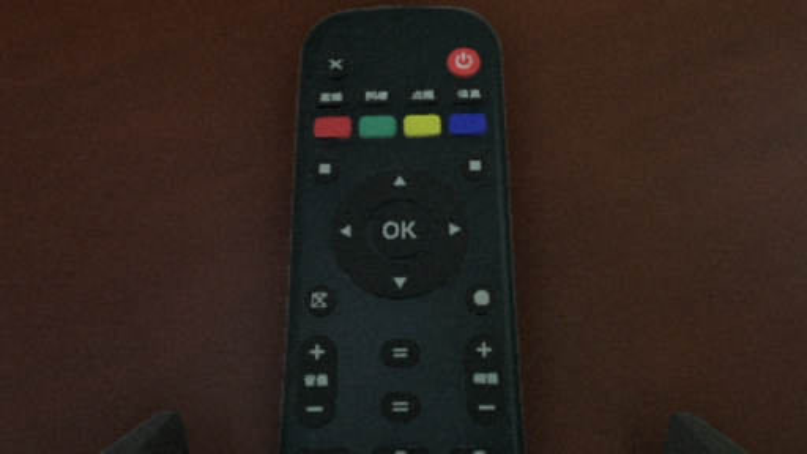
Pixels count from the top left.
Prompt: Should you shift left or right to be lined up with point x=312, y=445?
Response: left

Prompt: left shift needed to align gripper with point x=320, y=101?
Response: yes

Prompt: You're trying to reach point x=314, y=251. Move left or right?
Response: left

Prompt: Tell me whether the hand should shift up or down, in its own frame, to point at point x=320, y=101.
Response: up

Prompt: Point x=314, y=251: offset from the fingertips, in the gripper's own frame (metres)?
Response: left: 0.020 m, up: 0.015 m, forward: 0.032 m

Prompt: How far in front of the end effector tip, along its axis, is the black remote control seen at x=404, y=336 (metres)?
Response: roughly 0.020 m

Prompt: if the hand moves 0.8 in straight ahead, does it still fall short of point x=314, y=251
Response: yes

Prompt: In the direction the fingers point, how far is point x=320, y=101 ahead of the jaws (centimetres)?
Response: roughly 5.6 cm

